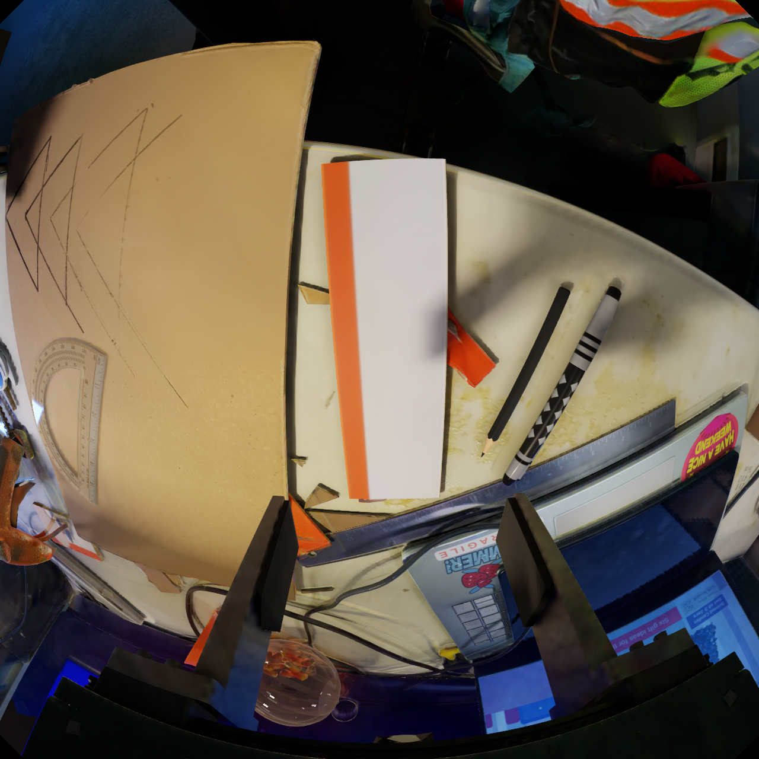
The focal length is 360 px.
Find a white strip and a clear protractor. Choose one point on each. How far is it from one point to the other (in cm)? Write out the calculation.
White strip: at (379, 310), depth: about 17.6 cm
Clear protractor: at (49, 359), depth: about 18.2 cm
Gap across the image: about 24.0 cm
Depth gap = 18.2 - 17.6 = 0.6 cm
Total distance = sqrt(gap across the image^2 + depth gap^2) = sqrt(24.0^2 + 0.6^2) = 24.0 cm
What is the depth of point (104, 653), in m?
0.256
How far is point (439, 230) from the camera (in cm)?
15.8
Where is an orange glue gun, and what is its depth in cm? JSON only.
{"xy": [15, 542], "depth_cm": 17.7}
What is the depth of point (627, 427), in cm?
20.6
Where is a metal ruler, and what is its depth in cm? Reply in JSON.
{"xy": [580, 459], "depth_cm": 21.5}
